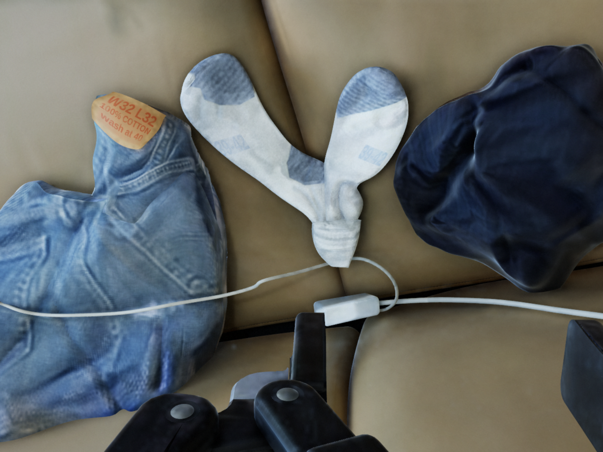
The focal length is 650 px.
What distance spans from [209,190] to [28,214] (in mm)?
199

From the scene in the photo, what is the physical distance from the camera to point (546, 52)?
60.7cm

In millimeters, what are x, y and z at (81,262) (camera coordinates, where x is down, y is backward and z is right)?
(40, -706, -239)

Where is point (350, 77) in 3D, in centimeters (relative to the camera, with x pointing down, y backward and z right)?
(-16.4, -71.5, 5.4)

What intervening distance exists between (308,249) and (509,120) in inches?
11.95

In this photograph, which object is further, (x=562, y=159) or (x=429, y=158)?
(x=429, y=158)

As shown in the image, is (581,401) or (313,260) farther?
(313,260)

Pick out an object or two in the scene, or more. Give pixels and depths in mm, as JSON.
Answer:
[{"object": "dark navy cloth", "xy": [526, 140], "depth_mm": 585}, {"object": "white charger", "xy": [364, 307], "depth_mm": 806}, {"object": "white socks", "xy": [362, 132], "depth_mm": 714}, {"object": "white charging cable", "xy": [79, 314], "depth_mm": 721}]

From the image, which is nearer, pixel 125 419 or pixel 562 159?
pixel 562 159

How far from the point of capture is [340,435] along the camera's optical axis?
105 mm

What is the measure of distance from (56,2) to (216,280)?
0.351 meters

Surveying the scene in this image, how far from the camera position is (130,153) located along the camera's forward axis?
665 mm

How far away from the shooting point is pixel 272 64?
0.724 m

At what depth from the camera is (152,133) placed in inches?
26.24

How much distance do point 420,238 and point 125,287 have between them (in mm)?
338

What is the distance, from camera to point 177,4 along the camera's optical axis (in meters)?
0.687

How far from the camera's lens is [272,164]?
0.740m

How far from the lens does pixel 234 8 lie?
69.5 centimetres
